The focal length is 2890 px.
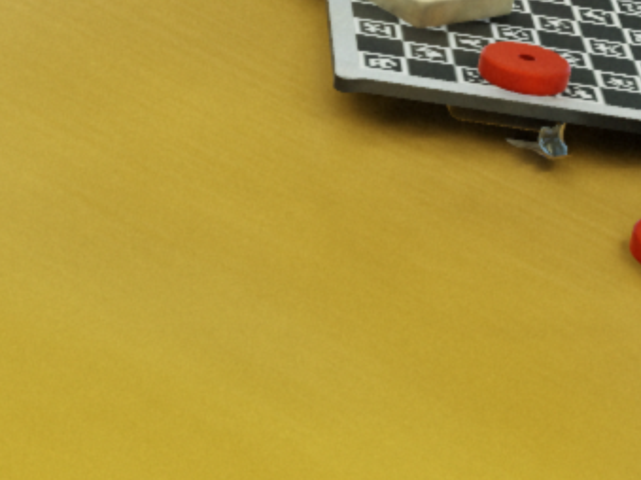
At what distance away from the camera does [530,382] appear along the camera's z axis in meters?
0.995

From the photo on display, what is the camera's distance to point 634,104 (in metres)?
1.160

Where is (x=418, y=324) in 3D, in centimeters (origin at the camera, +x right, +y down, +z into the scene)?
(3.5, 3.0, 101.7)

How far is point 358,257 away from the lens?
1.052m

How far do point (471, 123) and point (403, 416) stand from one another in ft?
0.774

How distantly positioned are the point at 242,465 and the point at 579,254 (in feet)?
0.713

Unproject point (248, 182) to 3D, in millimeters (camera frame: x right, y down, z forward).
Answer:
(-27, -22, 1090)

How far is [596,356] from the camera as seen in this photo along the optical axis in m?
1.019

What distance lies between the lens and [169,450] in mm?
919

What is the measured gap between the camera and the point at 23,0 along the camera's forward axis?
119.7 centimetres

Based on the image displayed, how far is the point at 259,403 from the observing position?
953mm

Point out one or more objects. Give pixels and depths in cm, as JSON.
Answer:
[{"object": "red token", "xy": [507, 72], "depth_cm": 114.4}]

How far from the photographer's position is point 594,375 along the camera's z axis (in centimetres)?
100.7
